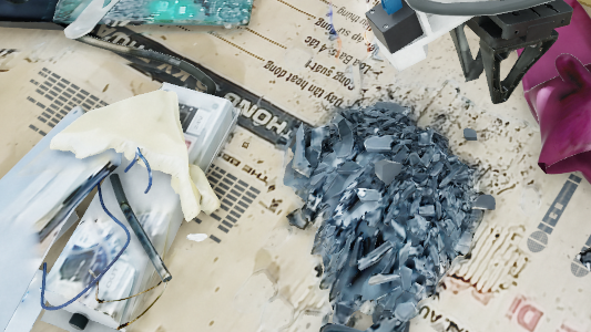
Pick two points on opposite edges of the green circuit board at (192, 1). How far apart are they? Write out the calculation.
Physical size ≈ 14.1 cm
Edge pixels: (121, 0), (253, 2)
Apparent size = √((253 − 121)² + (2 − 0)²) = 132 px
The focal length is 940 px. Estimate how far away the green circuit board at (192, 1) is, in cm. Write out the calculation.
Distance = focal length × physical size / apparent size = 940 × 14.1 / 132 = 100.4 cm
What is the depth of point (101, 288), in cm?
75.7
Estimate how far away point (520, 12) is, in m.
0.696
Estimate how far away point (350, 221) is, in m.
0.800
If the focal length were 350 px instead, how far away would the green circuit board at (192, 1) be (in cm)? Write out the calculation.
Distance = focal length × physical size / apparent size = 350 × 14.1 / 132 = 37.4 cm
